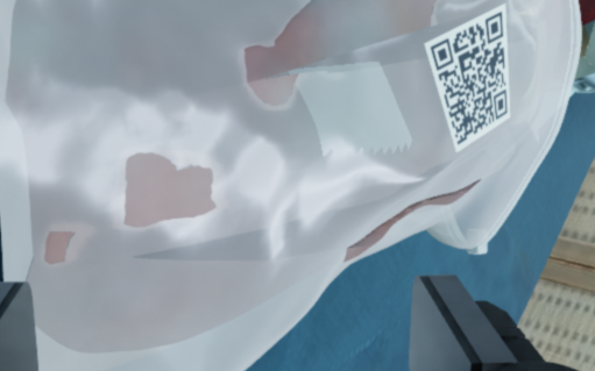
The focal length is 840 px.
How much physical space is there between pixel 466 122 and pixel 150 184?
0.11m

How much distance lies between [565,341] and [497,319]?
0.90m

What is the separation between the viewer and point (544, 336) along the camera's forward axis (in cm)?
99.7

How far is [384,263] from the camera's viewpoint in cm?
46.0

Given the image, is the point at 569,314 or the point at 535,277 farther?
the point at 569,314

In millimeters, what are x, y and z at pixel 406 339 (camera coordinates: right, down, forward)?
(64, 90, 498)

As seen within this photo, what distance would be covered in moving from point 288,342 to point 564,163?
34.8 cm

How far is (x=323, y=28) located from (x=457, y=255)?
0.31 m

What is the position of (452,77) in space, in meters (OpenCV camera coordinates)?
(0.051, -0.035, 0.280)

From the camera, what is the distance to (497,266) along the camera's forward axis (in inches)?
23.24

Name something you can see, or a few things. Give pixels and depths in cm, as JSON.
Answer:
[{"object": "translucent plastic bag", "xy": [122, 1], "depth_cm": 23.2}]

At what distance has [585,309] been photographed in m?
1.00

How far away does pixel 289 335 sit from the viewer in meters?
0.40

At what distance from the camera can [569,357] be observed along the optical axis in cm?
96.9

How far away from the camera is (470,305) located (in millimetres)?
136

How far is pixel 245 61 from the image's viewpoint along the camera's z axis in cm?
24.2
